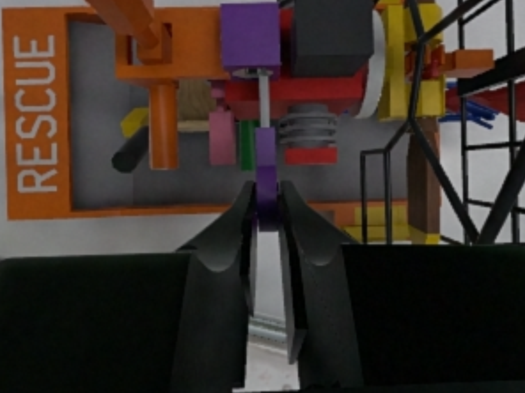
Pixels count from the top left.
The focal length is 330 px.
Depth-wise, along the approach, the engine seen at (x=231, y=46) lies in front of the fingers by 0.039 metres.
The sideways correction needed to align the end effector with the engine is 0.013 metres left.
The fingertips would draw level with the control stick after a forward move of 0.065 metres.
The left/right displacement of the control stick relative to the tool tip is 0.086 metres left.
